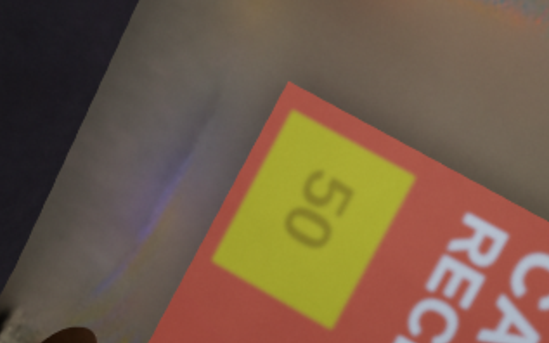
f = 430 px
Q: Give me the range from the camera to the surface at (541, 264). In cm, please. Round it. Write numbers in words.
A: eleven centimetres
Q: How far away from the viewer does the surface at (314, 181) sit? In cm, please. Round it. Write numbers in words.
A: eleven centimetres
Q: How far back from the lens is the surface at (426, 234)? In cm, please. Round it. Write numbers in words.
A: eleven centimetres
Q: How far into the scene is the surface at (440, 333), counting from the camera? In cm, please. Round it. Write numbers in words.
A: eleven centimetres
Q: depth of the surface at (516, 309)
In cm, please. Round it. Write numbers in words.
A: eleven centimetres
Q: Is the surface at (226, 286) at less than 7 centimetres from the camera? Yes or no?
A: no
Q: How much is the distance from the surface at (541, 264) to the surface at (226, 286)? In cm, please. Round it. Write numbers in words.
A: eight centimetres
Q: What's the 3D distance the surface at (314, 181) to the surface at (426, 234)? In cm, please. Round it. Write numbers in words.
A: three centimetres
